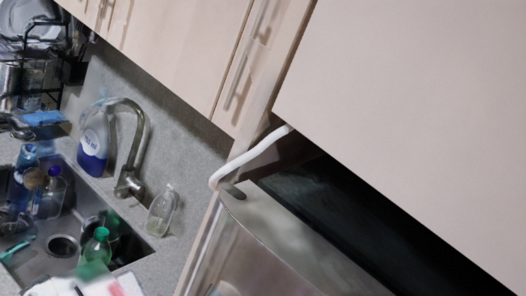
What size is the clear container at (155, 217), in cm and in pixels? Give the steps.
True span ≈ 17.5 cm
Edge pixels: (151, 236), (170, 185)
Span in pixels = sqrt((170 - 151)^2 + (236 - 185)^2) = 54 px
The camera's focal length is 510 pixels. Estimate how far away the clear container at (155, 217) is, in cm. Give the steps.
Distance from the camera = focal length * true span / span in pixels = 510 * 17.5 / 54 = 165.3 cm
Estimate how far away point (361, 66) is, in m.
0.43
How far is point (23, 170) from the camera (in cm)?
161.5
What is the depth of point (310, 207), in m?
0.49
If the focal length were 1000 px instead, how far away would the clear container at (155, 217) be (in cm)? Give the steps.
Distance from the camera = focal length * true span / span in pixels = 1000 * 17.5 / 54 = 324.1 cm
